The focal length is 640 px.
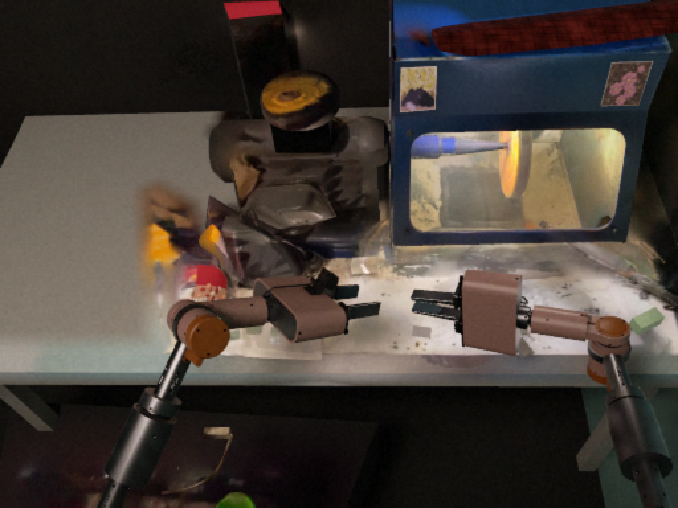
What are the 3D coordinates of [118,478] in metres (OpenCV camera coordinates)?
(-0.276, 0.281, 0.798)

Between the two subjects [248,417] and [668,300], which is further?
[248,417]

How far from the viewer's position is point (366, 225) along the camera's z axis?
121.2 cm

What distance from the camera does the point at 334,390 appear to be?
1882 mm

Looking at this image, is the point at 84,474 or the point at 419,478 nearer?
the point at 84,474

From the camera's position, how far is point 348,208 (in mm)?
1175

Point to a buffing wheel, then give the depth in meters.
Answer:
(290, 103), 1.067 meters

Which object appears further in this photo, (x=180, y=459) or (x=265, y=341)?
(x=180, y=459)

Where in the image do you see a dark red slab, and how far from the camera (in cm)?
[638,24], 85.8 cm

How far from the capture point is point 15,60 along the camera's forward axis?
1444 mm

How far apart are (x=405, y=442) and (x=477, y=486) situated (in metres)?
0.219

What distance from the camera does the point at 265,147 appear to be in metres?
1.127

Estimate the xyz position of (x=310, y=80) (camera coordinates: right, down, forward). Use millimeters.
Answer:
(-49, -300, 1100)

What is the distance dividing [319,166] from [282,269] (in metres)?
0.216

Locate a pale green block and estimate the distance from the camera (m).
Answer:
[638, 326], 1.095 m

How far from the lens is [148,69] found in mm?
1452

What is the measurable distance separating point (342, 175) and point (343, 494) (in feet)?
2.527

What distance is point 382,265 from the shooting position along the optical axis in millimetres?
1230

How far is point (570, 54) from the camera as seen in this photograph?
34.36 inches

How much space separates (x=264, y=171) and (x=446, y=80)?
0.361 metres
